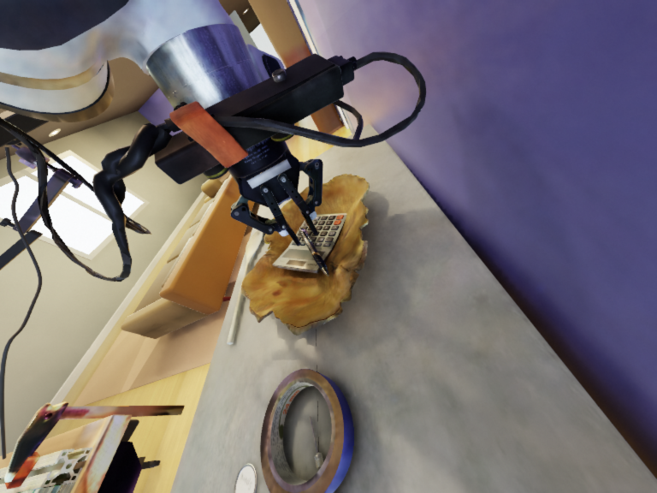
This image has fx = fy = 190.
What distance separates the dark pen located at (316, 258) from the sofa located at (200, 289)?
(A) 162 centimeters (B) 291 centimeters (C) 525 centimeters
(A) 162 centimeters
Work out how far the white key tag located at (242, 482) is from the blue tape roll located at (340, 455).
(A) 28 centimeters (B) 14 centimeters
(B) 14 centimeters
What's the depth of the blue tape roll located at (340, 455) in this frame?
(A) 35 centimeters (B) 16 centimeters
(B) 16 centimeters
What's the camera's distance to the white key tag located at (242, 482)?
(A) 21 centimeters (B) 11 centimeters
(A) 21 centimeters
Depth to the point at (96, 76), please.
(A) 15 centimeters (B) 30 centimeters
(A) 15 centimeters
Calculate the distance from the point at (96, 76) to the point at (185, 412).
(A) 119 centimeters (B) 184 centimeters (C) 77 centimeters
(B) 184 centimeters
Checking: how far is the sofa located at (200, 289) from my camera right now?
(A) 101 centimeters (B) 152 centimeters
(B) 152 centimeters
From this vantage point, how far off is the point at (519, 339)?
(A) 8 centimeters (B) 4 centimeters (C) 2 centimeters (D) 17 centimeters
(D) 17 centimeters
